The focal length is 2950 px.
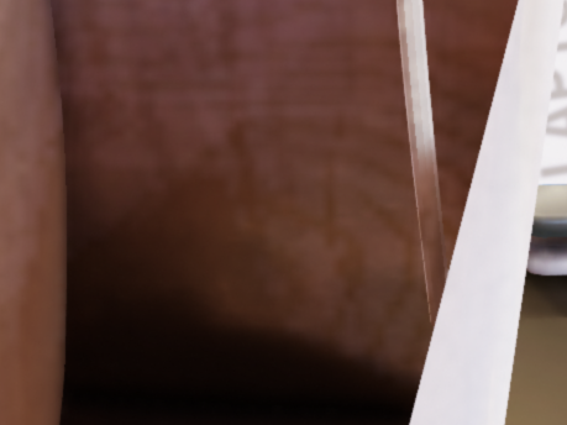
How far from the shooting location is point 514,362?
30.53 inches

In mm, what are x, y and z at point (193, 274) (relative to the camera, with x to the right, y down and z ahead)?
(-22, 15, 727)

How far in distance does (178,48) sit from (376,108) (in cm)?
4.8

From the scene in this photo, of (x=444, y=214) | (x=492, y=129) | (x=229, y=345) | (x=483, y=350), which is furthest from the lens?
(x=229, y=345)

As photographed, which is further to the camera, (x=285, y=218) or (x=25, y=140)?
(x=285, y=218)

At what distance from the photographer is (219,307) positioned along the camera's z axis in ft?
2.419

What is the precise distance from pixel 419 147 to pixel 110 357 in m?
0.303

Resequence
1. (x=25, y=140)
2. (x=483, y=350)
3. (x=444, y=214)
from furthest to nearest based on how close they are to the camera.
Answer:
(x=444, y=214) > (x=25, y=140) > (x=483, y=350)

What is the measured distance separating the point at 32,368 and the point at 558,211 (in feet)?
0.549

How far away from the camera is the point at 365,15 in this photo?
0.646 meters

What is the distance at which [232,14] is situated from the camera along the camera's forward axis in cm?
64.8

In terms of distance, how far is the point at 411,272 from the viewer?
71.9 centimetres

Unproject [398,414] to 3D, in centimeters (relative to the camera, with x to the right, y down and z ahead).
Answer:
(3.0, 5.2, 76.5)

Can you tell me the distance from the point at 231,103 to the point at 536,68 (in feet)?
0.481

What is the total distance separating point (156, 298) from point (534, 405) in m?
0.105

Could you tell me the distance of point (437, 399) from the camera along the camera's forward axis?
459mm

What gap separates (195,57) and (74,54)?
27 mm

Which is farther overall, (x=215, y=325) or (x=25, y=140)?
(x=215, y=325)

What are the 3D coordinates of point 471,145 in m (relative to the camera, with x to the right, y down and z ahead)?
(0.043, -0.016, 0.679)

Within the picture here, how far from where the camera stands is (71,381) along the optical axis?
0.774 metres

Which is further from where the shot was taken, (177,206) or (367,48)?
(177,206)

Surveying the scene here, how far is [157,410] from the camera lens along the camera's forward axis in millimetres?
773

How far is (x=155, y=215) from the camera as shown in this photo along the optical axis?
70.8cm
